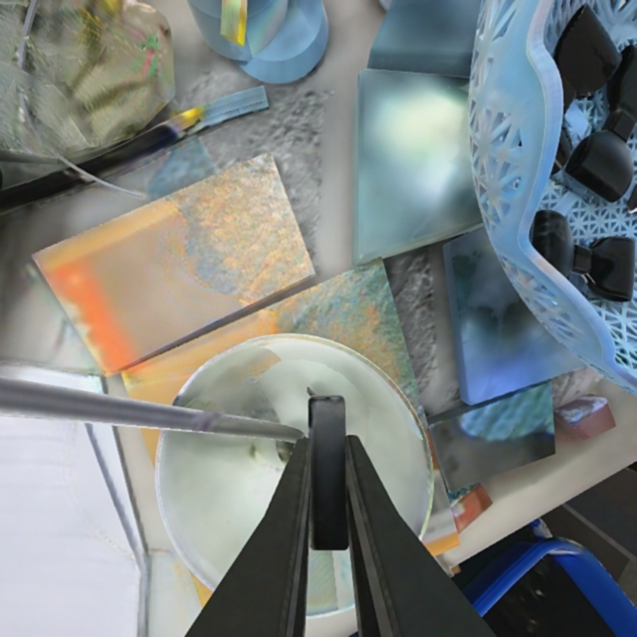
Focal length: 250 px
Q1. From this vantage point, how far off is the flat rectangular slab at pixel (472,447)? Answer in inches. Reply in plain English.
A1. As far as I can tell, the flat rectangular slab at pixel (472,447) is 6.0 in from the camera.

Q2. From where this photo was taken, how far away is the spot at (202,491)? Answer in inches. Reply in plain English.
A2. The range from the camera to the spot at (202,491) is 4.3 in.

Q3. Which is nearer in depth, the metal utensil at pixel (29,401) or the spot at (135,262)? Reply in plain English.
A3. Looking at the metal utensil at pixel (29,401) and the spot at (135,262), what sits nearer the lens is the metal utensil at pixel (29,401).

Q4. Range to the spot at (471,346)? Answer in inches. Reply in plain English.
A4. The spot at (471,346) appears at a camera distance of 5.9 in.

